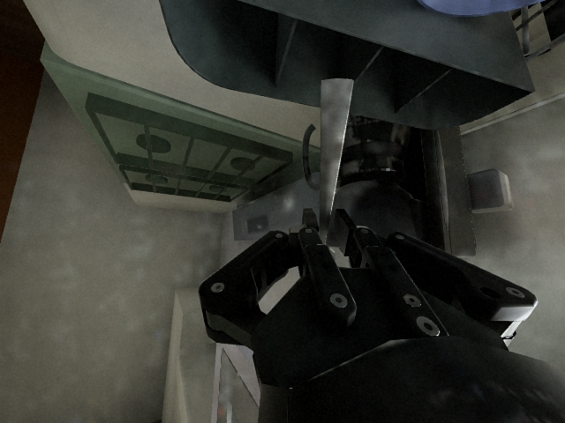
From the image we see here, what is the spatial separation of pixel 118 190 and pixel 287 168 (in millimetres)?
1469

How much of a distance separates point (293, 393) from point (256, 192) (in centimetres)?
96.9

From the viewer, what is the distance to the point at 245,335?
0.243ft

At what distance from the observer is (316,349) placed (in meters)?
0.060

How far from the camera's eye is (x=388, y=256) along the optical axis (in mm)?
92

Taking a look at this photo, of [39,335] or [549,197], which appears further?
[39,335]

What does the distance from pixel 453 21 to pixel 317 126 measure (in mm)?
342

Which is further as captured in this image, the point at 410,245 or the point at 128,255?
the point at 128,255

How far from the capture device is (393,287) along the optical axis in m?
0.075

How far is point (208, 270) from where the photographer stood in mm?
1763

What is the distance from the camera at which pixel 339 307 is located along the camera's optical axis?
67 mm

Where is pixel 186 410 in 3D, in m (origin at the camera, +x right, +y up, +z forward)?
(-0.299, -0.621, 0.632)

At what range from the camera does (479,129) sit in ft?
1.182

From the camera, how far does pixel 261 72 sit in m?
0.195

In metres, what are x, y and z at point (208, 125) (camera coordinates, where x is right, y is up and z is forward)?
(-0.178, 0.208, 0.490)

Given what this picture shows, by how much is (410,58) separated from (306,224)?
0.223 metres

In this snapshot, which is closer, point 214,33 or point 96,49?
point 214,33

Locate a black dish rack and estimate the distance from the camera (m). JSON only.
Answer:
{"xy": [554, 28], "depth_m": 0.177}
